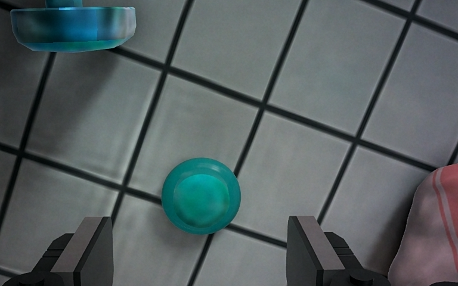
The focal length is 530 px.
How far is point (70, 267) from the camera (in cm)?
11.8
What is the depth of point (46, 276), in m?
0.111
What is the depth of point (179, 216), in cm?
19.0
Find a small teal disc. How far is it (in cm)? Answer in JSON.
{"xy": [216, 203], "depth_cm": 18.9}
